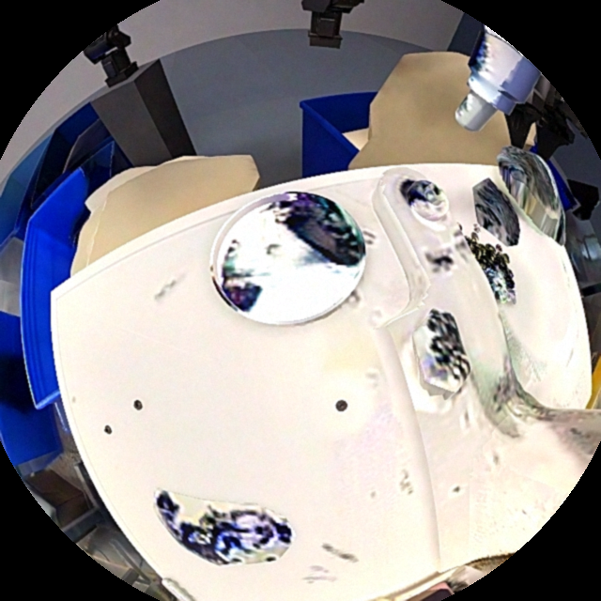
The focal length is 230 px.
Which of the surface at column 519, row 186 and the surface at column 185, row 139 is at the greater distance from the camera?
The surface at column 185, row 139
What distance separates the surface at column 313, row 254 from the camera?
13.5 cm
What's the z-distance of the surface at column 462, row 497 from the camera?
8.1 cm
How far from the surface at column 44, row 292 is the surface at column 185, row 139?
86.5 cm
